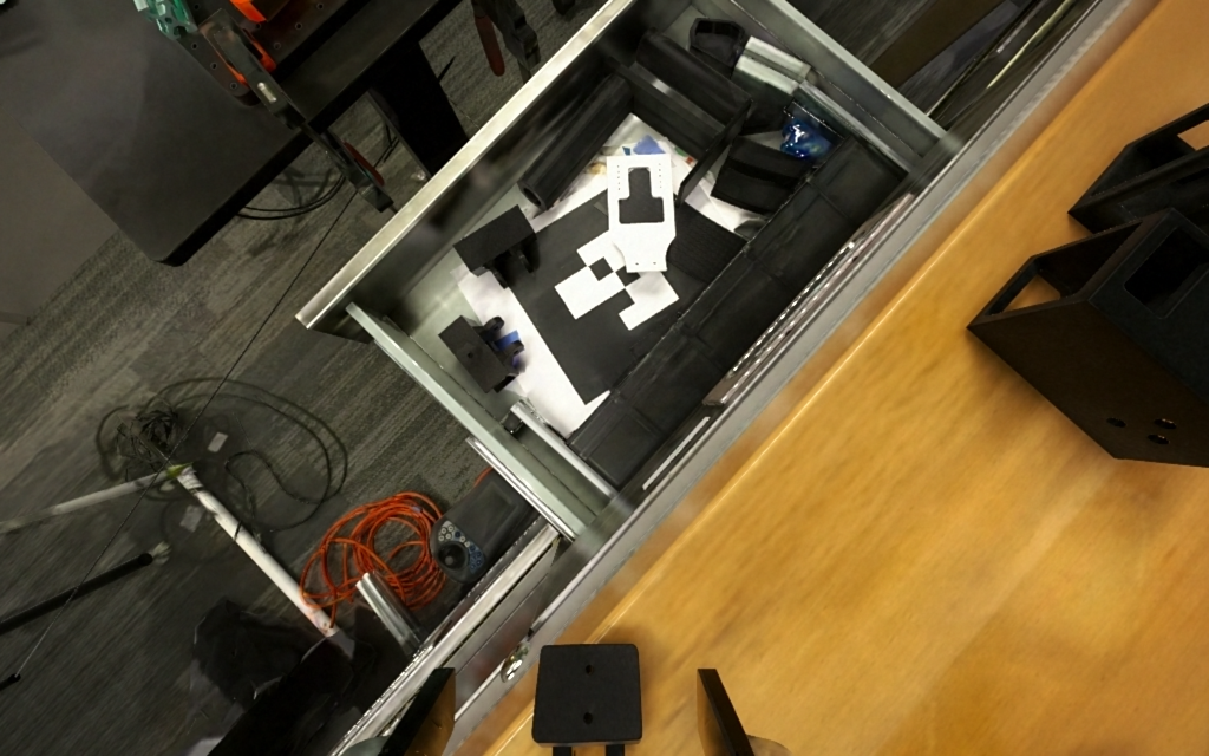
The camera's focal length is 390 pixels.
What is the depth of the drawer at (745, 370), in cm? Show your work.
True size ≈ 57.2 cm
Endpoints: (537, 605), (1033, 49)
Size in the image = √((1033 - 537)² + (605 - 49)²) = 745 px
Depth = focal length · true size / size in the image = 390 · 57.2 / 745 = 29.9 cm
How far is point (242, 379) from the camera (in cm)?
112.6
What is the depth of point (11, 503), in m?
1.106
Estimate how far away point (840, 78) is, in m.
0.390
